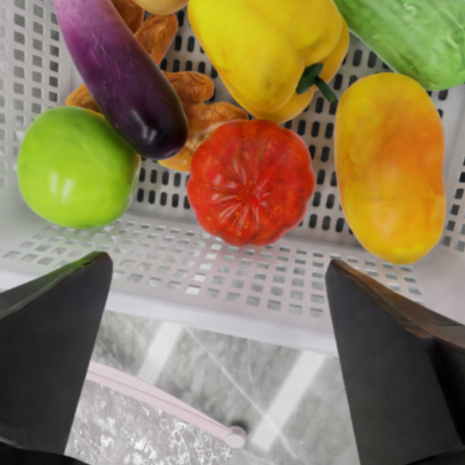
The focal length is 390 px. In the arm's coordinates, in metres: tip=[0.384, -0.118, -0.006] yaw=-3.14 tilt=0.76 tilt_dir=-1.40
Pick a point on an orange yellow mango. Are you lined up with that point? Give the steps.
Orange yellow mango: at (395, 131)
Where the gripper would land if it went straight down: (248, 222)
Gap right in the image ≈ 0.078 m
Gap up in the image ≈ 0.053 m
Image right, in the arm's axes = (cos(yaw), sin(yaw)) = (cos(-3.14), sin(-3.14)) = (-1.000, -0.002)
Image up, in the arm's axes = (-sin(yaw), cos(yaw)) = (0.002, -1.000)
Move = gap right * image right + gap up * image up = 0.078 * (-1.000, -0.002) + 0.053 * (0.002, -1.000) = (-0.078, -0.053) m
Target = tip + move = (0.384, -0.118) + (-0.078, -0.053) = (0.306, -0.171) m
Length of the move = sqrt((-0.078)^2 + (-0.053)^2) = 0.094 m
Lined up (within 0.02 m)? 0.094 >= 0.02, so no
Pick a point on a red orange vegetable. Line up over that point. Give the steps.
Red orange vegetable: at (247, 176)
Where the gripper would land if it went straight down: (248, 222)
Gap right in the image ≈ -0.001 m
Gap up in the image ≈ 0.027 m
Image right, in the arm's axes = (cos(yaw), sin(yaw)) = (cos(-3.14), sin(-3.14)) = (-1.000, -0.002)
Image up, in the arm's axes = (-sin(yaw), cos(yaw)) = (0.002, -1.000)
Move = gap right * image right + gap up * image up = -0.001 * (-1.000, -0.002) + 0.027 * (0.002, -1.000) = (0.001, -0.027) m
Target = tip + move = (0.384, -0.118) + (0.001, -0.027) = (0.385, -0.145) m
Length of the move = sqrt(0.001^2 + (-0.027)^2) = 0.027 m
Already lined up (within 0.02 m)? 0.027 >= 0.02, so no
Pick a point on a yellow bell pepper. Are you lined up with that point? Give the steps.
Yellow bell pepper: at (263, 62)
Where the gripper would land if it went straight down: (248, 222)
Gap right in the image ≈ 0.007 m
Gap up in the image ≈ 0.085 m
Image right, in the arm's axes = (cos(yaw), sin(yaw)) = (cos(-3.14), sin(-3.14)) = (-1.000, -0.002)
Image up, in the arm's axes = (-sin(yaw), cos(yaw)) = (0.002, -1.000)
Move = gap right * image right + gap up * image up = 0.007 * (-1.000, -0.002) + 0.085 * (0.002, -1.000) = (-0.007, -0.085) m
Target = tip + move = (0.384, -0.118) + (-0.007, -0.085) = (0.377, -0.203) m
Length of the move = sqrt((-0.007)^2 + (-0.085)^2) = 0.085 m
Lined up (within 0.02 m)? 0.085 >= 0.02, so no
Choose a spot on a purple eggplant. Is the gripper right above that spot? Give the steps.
Purple eggplant: at (139, 114)
Where the gripper would land if it went straight down: (248, 222)
Gap right in the image ≈ -0.063 m
Gap up in the image ≈ 0.060 m
Image right, in the arm's axes = (cos(yaw), sin(yaw)) = (cos(-3.14), sin(-3.14)) = (-1.000, -0.002)
Image up, in the arm's axes = (-sin(yaw), cos(yaw)) = (0.002, -1.000)
Move = gap right * image right + gap up * image up = -0.063 * (-1.000, -0.002) + 0.060 * (0.002, -1.000) = (0.063, -0.060) m
Target = tip + move = (0.384, -0.118) + (0.063, -0.060) = (0.447, -0.178) m
Length of the move = sqrt(0.063^2 + (-0.060)^2) = 0.087 m
Lined up (within 0.02 m)? 0.087 >= 0.02, so no
